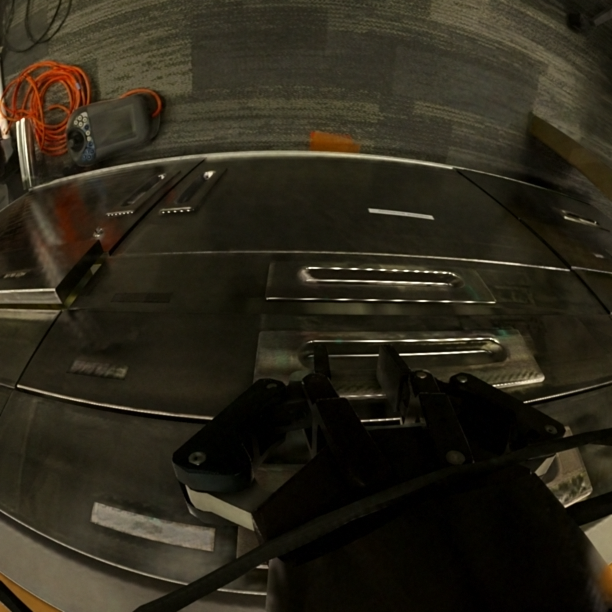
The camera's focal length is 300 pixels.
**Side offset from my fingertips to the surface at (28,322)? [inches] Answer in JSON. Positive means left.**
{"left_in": 11.0}

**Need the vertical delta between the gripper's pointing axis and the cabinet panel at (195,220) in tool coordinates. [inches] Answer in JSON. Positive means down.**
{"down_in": -3.2}

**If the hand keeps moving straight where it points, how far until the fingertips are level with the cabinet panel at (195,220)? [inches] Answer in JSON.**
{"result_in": 8.1}

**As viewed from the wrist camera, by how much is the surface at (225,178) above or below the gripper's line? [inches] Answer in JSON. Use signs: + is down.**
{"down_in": -6.0}

